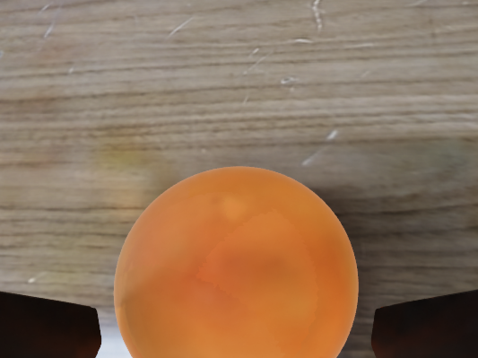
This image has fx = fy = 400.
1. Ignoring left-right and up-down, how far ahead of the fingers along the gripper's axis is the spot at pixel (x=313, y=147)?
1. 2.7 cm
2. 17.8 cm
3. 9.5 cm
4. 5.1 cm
3
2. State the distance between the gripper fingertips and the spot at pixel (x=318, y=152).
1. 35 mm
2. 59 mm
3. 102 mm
3
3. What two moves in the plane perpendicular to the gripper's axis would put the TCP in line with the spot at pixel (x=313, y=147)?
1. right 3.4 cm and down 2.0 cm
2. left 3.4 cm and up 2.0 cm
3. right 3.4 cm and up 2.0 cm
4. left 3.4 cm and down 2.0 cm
3
